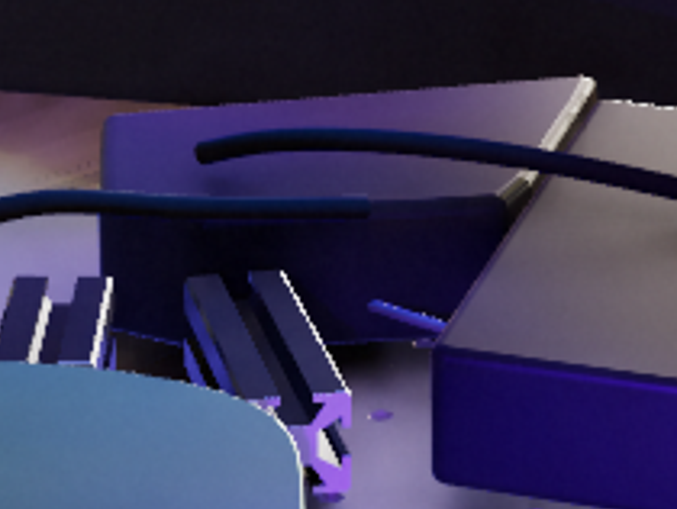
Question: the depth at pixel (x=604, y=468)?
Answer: 22.9 inches

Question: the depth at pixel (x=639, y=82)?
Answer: 32.7 inches

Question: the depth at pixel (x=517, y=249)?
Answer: 25.1 inches

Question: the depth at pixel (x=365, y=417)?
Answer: 25.4 inches

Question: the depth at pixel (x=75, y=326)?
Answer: 24.3 inches

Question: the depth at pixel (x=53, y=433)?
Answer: 22.0 inches

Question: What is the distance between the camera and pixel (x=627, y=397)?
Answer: 22.7 inches

